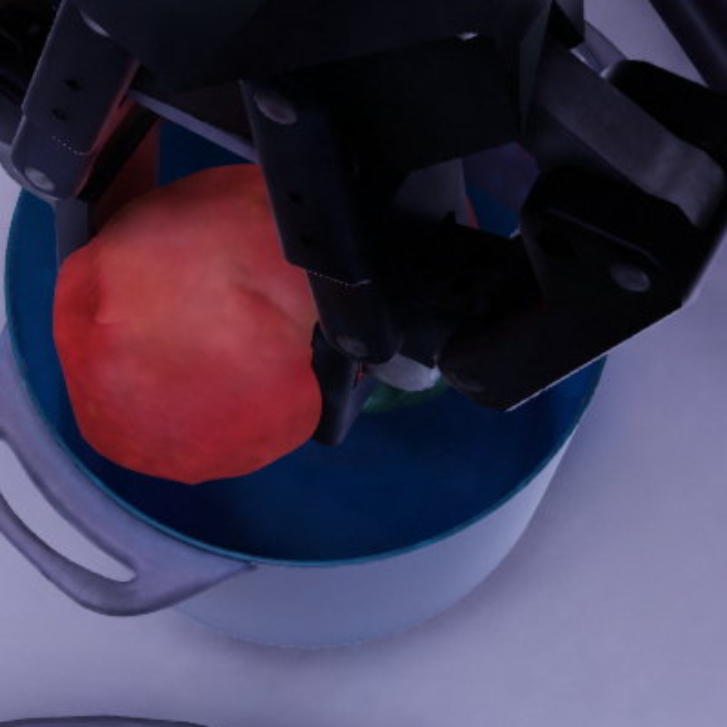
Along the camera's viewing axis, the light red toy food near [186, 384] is 35.0 cm out.
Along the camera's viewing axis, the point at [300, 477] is 48.8 cm out.
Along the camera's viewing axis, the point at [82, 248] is 35.7 cm out.
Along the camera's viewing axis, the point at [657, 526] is 49.2 cm out.
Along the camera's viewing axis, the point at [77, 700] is 47.6 cm out.
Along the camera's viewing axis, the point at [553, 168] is 28.6 cm out.
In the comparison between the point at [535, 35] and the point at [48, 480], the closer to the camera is the point at [535, 35].
